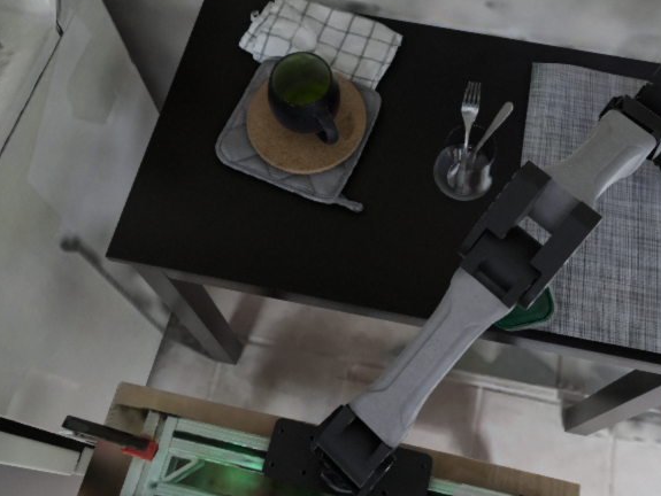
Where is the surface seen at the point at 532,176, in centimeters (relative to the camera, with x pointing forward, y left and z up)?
(67.2, -19.5, 6.9)

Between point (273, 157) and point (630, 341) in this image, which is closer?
point (630, 341)

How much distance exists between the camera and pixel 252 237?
40.82 inches

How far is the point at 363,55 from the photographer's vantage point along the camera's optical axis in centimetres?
112.1

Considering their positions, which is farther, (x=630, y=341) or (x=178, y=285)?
(x=178, y=285)

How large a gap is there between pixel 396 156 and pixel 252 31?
0.31 metres

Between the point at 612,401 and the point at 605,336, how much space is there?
1.377 feet

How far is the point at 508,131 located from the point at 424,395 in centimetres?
50.6

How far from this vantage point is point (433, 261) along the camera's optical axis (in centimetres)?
101.1

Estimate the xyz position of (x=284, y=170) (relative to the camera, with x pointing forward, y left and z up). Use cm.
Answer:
(105.7, 6.8, 11.6)

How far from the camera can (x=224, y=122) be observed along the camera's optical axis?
1.11m

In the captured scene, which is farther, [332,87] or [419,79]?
[419,79]

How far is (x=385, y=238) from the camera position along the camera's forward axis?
3.368 ft

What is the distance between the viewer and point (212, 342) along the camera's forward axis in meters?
1.53

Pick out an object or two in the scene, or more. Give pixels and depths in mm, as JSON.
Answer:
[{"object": "white checked towel", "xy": [282, 20], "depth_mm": 1113}, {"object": "gray pot holder", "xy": [329, 183], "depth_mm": 1049}, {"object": "black mug", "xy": [314, 109], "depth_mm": 976}]

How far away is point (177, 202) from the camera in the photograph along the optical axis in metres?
1.06

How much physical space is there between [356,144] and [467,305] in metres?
0.42

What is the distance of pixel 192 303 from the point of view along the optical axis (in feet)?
4.18
